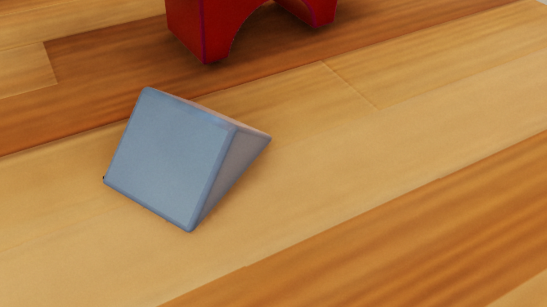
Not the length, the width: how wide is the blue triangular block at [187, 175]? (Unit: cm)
3.2 cm.
